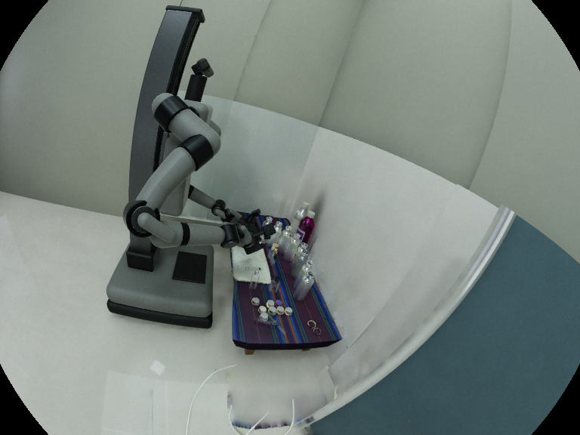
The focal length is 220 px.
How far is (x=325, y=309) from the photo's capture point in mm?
933

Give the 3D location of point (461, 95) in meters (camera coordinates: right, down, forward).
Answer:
(0.551, -0.393, 0.496)

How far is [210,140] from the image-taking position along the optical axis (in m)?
0.532

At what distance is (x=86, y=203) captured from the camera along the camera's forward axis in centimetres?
118.2

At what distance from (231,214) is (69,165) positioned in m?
1.357

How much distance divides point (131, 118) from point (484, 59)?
174.0 centimetres

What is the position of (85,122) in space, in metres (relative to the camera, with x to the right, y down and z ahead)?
(-1.344, -0.623, 0.939)

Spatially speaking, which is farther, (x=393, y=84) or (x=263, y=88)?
(x=263, y=88)

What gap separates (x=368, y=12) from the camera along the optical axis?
0.972 m

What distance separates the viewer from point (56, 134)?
0.870 meters

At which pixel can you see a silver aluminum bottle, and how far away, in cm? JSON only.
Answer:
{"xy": [310, 280], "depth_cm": 88.9}

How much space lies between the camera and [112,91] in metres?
0.923

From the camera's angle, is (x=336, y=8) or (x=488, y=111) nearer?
(x=488, y=111)

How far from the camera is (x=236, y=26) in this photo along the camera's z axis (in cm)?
97.6

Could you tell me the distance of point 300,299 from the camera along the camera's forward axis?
36.67 inches

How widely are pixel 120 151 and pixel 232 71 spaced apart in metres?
0.885

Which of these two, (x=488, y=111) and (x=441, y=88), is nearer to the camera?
(x=488, y=111)

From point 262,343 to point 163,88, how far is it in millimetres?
912
